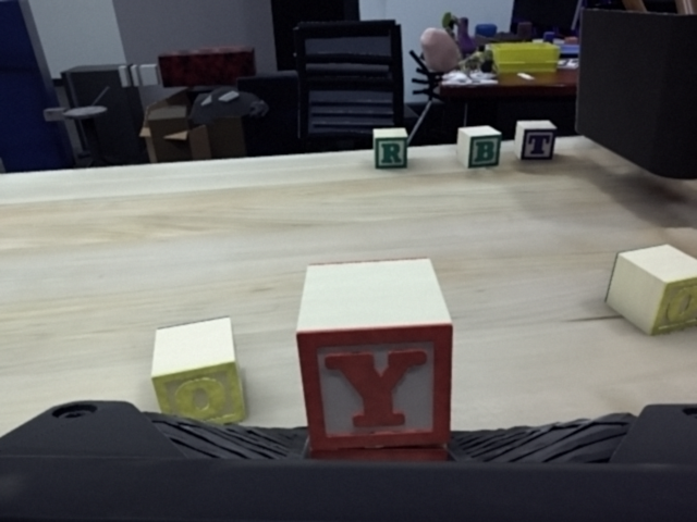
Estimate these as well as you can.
Need depth of the letter block seen at (x=479, y=139) from the camera. Answer in cm.
44.1 centimeters.
What depth would a depth sensor at the camera report for point (x=567, y=90) in cm?
134.0 centimeters.
How far from the camera would you say point (x=193, y=310) is in cm?
26.5 centimeters.
Is point (x=339, y=344) less than 20 centimeters away from where the picture was taken?
Yes.
Does point (x=400, y=344) appear closer to the camera than point (x=130, y=215) in this picture?
Yes.
For this image, determine the depth of point (x=532, y=495). Answer in cm.
2.9 centimeters.
Work out how far point (x=460, y=96) is from the camera's viewpoint. Answer in cm.
137.7 centimeters.
